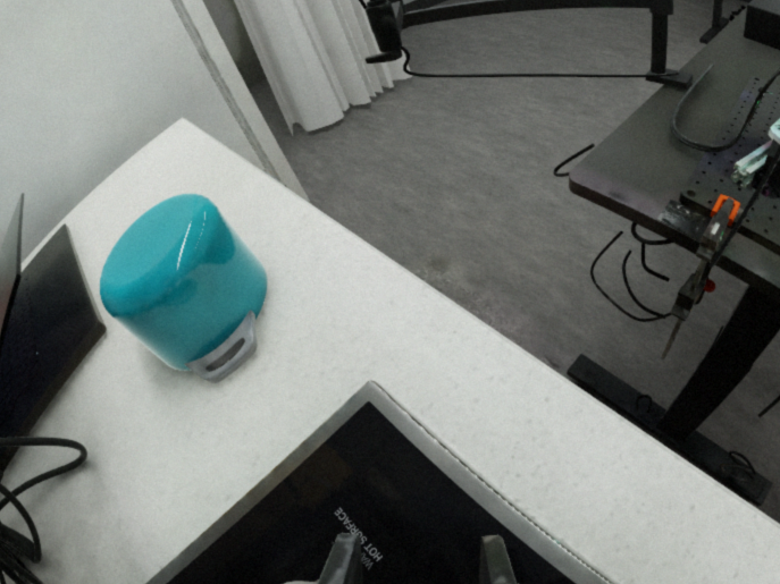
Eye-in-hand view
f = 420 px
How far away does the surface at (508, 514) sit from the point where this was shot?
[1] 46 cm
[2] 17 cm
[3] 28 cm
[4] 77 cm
[2]
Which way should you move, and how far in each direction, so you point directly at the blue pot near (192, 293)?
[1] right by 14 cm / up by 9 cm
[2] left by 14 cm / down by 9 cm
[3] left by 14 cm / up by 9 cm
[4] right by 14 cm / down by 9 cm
[3]
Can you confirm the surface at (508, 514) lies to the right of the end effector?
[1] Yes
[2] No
[1]
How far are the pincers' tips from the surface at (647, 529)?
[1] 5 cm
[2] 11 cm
[2]
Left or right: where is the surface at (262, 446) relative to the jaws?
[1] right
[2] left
[2]
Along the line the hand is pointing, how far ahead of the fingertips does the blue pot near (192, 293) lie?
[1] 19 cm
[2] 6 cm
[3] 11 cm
[3]
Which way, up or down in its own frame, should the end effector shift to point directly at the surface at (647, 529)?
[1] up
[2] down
[2]
